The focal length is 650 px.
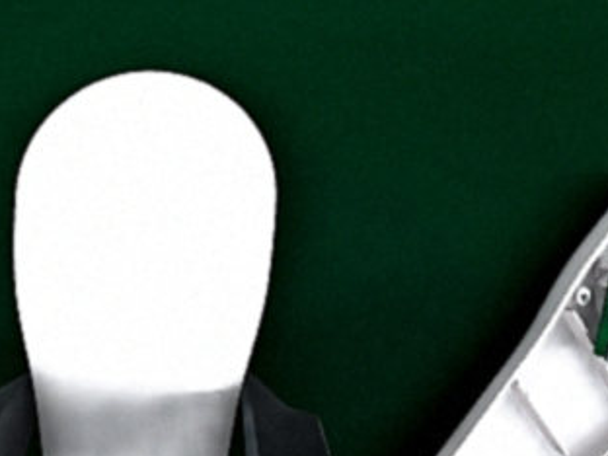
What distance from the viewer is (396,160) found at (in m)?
0.18

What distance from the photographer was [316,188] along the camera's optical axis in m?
0.18

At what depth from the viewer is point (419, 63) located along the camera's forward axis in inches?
7.40

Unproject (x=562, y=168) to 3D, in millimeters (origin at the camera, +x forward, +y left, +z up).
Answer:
(192, -81, 19)

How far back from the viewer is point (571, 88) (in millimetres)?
196

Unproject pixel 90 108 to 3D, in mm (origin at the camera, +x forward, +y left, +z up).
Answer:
(147, 50, 29)

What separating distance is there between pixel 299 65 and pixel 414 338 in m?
0.08

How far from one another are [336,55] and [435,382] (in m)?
0.10

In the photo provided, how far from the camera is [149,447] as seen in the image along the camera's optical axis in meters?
0.13

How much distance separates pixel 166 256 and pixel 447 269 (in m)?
0.08

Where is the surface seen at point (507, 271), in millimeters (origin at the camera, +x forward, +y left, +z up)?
(186, -60, -12)

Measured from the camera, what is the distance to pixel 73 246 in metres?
0.14

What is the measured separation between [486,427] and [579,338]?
0.127 feet

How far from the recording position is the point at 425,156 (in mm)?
185

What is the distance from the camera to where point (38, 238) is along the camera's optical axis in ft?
0.45

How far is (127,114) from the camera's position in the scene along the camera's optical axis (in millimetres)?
147
